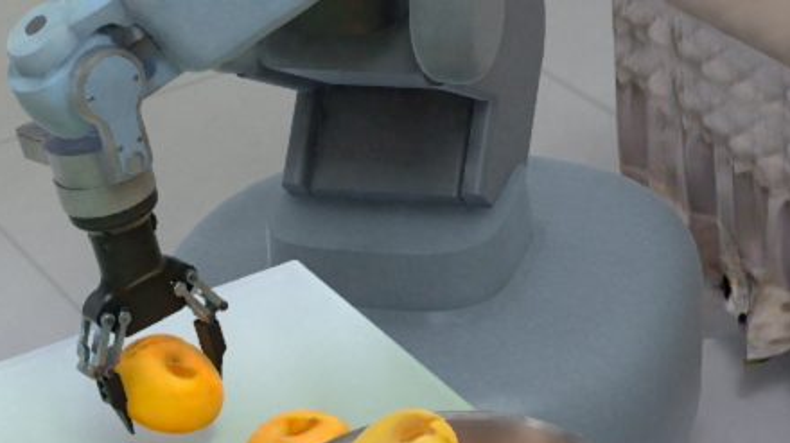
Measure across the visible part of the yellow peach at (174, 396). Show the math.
Physical size ≈ 8.6 cm
Opposite edges: (156, 333), (185, 433)
Apparent size = √((185 − 156)² + (433 − 333)²) = 104 px
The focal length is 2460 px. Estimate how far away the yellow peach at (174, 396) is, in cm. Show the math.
Depth = focal length × physical size / apparent size = 2460 × 8.6 / 104 = 203.4 cm
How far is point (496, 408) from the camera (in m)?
2.264
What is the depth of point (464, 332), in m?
2.339
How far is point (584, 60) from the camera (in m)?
3.483
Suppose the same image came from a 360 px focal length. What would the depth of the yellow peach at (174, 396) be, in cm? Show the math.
Depth = focal length × physical size / apparent size = 360 × 8.6 / 104 = 29.8 cm
